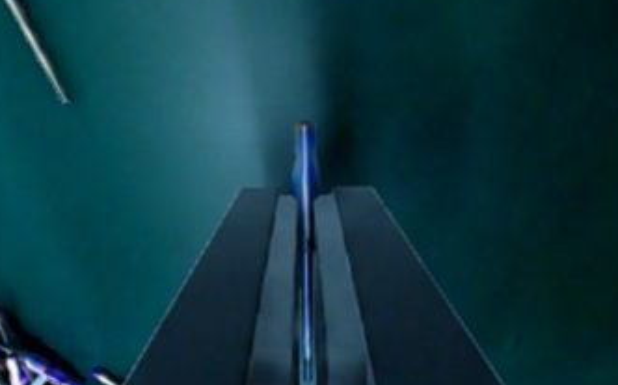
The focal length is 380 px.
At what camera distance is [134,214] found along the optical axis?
95 millimetres

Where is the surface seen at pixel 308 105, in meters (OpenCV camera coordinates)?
(-0.001, -0.020, 0.087)

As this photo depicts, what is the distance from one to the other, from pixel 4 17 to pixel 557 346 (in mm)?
164

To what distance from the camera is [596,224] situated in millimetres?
100

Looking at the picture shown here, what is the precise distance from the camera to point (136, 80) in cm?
8.4

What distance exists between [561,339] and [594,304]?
0.044 ft

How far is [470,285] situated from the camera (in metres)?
0.10

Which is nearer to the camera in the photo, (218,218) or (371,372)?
(371,372)

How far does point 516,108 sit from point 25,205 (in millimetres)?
123

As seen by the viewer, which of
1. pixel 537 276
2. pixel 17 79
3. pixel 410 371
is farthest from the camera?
pixel 537 276

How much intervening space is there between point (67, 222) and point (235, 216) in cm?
7.0

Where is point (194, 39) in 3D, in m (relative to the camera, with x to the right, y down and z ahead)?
(-0.026, -0.034, 0.082)

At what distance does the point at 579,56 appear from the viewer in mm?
86

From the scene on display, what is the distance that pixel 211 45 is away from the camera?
8.2cm

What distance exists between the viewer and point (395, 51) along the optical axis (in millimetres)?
84

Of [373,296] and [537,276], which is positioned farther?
[537,276]

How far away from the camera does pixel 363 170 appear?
9.3cm

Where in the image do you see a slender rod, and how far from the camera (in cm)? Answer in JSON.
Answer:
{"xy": [306, 222], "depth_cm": 6.0}
